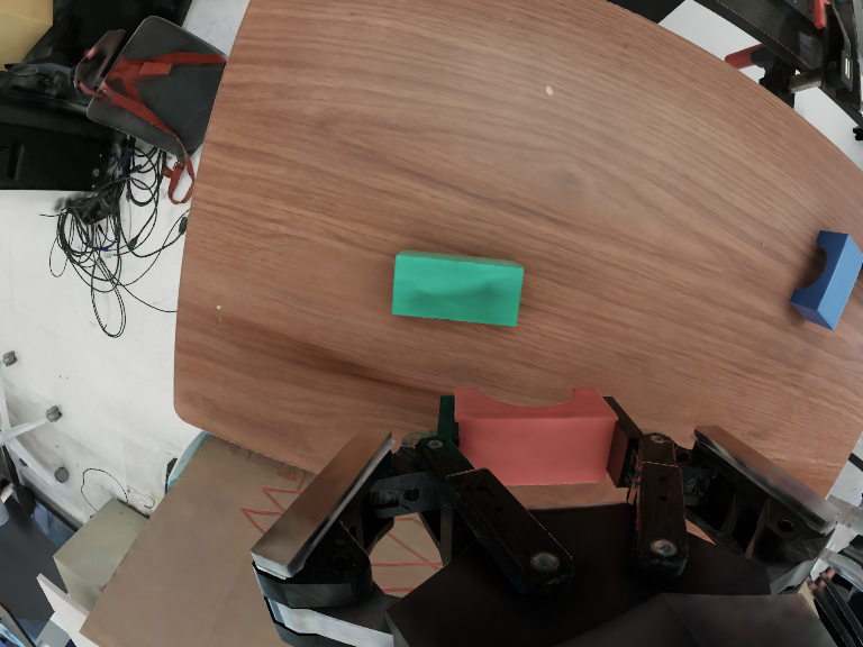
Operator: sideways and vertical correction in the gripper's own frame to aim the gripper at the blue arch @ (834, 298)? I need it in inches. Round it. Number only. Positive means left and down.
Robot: -9, -2
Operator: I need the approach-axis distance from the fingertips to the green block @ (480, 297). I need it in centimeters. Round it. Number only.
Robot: 3
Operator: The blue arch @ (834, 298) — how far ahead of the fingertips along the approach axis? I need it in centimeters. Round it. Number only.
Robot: 3
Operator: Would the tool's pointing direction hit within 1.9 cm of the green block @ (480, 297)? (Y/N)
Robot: N
